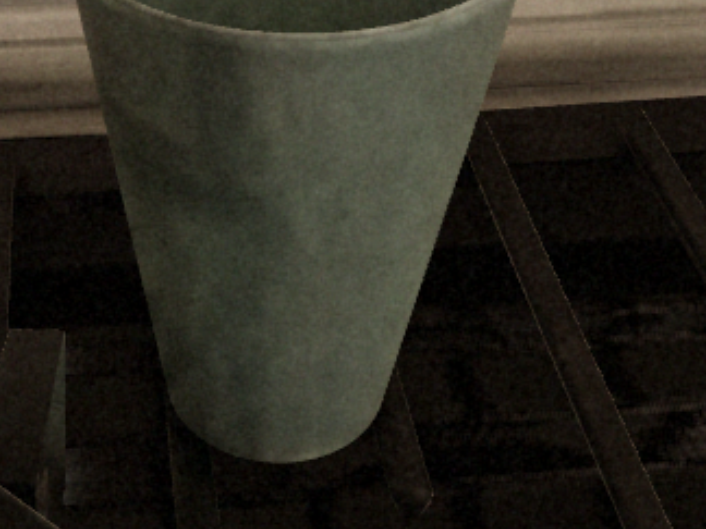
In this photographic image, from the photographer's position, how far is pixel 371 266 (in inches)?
10.22

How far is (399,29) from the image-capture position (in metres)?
0.21

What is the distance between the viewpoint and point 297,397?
0.940ft

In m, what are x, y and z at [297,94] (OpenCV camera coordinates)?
(-0.010, -0.029, 0.218)

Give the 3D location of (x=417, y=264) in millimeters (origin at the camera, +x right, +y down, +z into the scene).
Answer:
(13, 0, 274)

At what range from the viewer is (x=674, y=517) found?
0.39 metres

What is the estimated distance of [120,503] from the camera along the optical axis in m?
0.37

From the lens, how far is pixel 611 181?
1.500ft

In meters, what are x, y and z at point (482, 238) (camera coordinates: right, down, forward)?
(0.041, -0.009, 0.429)

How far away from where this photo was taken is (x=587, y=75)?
0.51 m

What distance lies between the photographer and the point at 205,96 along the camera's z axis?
22.1 cm

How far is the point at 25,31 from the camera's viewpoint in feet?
1.51
